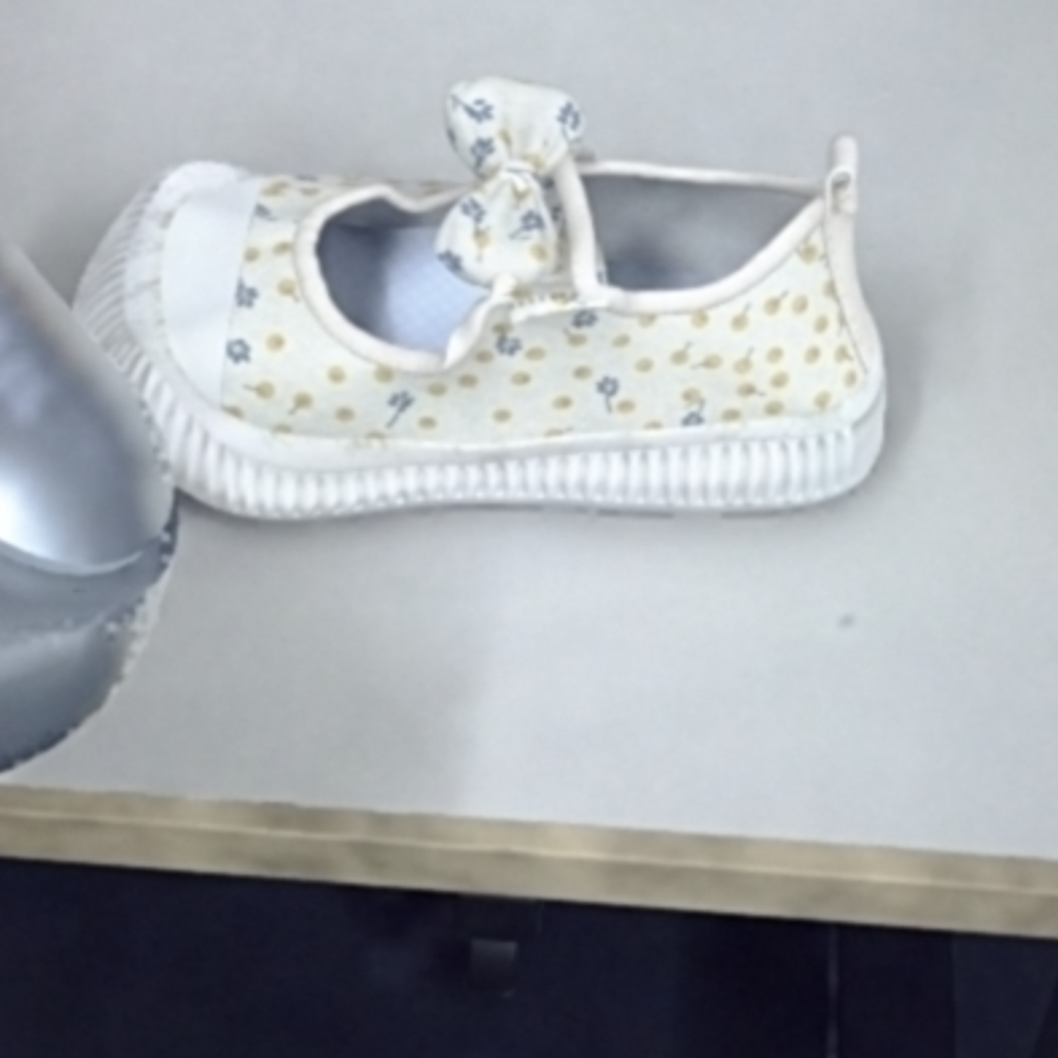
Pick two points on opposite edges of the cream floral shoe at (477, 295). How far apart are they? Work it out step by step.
Physical span ~ 17.4 cm
Opposite edges: (73, 301), (861, 291)
Span in the image = sqrt((861 - 73)**2 + (301 - 291)**2) = 788 px
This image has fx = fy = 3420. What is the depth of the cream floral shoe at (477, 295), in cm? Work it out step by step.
Distance from the camera = focal length * physical span / span in the image = 3420 * 17.4 / 788 = 75.5 cm
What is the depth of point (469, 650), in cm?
74.6
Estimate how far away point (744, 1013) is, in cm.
158.1
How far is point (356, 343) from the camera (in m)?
0.738
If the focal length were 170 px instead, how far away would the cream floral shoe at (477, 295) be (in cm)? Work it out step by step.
Distance from the camera = focal length * physical span / span in the image = 170 * 17.4 / 788 = 3.8 cm
